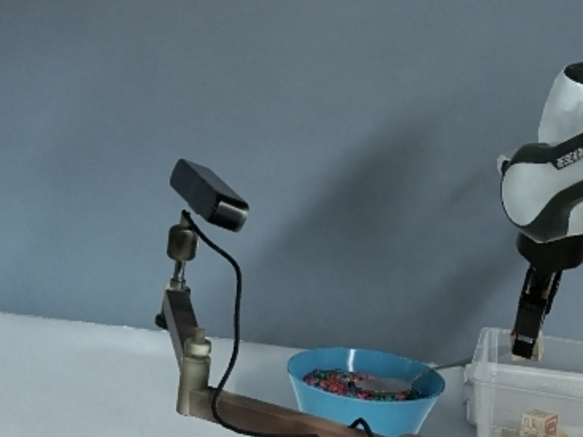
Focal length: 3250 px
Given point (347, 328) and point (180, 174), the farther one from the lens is point (347, 328).
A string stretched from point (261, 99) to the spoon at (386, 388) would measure 39 centimeters.
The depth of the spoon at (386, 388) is 358 centimeters.
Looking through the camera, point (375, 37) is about 372 centimeters away.
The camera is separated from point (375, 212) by 377 centimeters.
